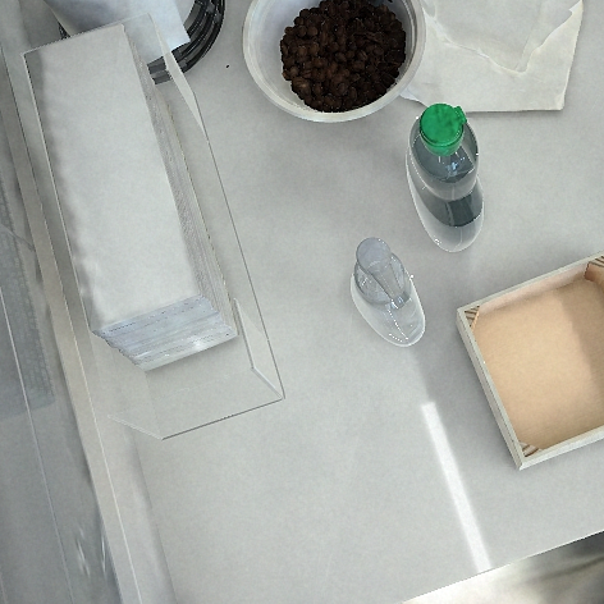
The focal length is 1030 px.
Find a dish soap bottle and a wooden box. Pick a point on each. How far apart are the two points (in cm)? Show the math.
Dish soap bottle: at (447, 188), depth ~ 74.6 cm
Wooden box: at (570, 324), depth ~ 87.1 cm
Gap in the image plane ~ 15.9 cm
Depth gap = 87.1 - 74.6 = 12.5 cm
Distance = sqrt(gap in the image plane**2 + depth gap**2) = sqrt(15.9**2 + 12.5**2) = 20.2 cm
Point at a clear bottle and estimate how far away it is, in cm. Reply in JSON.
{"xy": [403, 312], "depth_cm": 79.8}
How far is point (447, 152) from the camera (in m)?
0.710
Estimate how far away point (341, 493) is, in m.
0.849
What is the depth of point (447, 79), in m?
0.945
